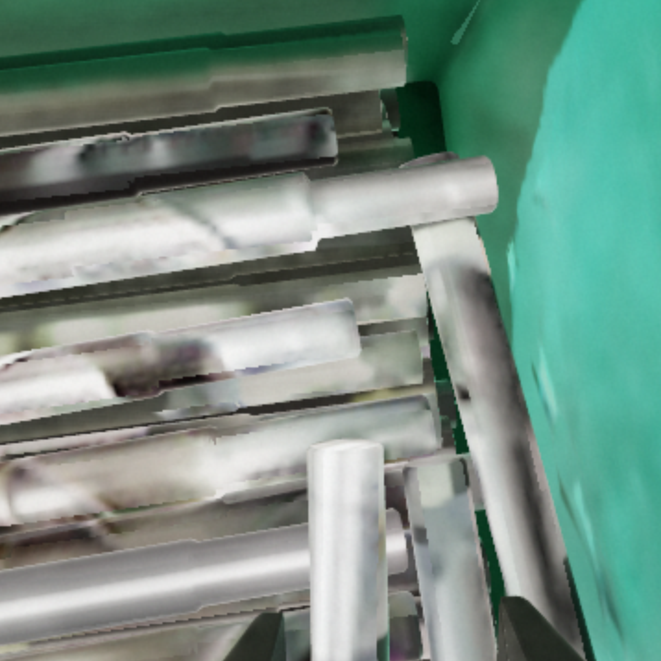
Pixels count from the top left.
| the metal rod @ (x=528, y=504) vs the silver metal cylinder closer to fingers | silver metal cylinder |
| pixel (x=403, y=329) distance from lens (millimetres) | 156 |
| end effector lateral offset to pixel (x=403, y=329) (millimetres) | 4 to the right |
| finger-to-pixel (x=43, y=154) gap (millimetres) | 88 |
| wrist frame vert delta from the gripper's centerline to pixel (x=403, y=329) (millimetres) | 16 up |
